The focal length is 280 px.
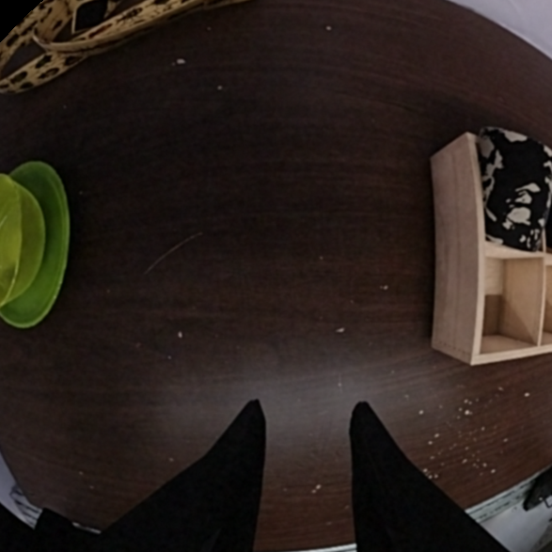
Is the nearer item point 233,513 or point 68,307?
point 233,513

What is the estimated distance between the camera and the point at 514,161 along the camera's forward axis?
116 mm

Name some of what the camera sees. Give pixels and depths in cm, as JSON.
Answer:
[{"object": "wooden compartment box", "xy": [492, 282], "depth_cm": 19.1}, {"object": "yellow-green bowl", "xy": [7, 218], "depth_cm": 17.9}, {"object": "patterned tan strip", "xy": [232, 0], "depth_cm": 17.6}]

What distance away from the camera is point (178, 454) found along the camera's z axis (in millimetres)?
205

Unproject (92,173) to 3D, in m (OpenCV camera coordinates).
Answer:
(-0.158, -0.091, 0.193)

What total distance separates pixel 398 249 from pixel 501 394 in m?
0.208

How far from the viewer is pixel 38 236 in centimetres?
16.3

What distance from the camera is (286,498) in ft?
0.685

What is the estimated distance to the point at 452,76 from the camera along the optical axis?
0.190 m

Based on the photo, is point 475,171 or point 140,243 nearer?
point 475,171

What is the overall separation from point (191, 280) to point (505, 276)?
0.266 metres

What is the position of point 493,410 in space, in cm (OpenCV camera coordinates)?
(23.5, 14.2, 20.8)

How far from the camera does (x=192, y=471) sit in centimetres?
5.3

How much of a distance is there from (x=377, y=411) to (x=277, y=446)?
9.2 cm

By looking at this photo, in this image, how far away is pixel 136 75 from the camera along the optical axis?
18.9 cm

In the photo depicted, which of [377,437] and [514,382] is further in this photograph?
[514,382]

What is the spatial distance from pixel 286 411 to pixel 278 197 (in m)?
0.165

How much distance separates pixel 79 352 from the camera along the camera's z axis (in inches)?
7.86
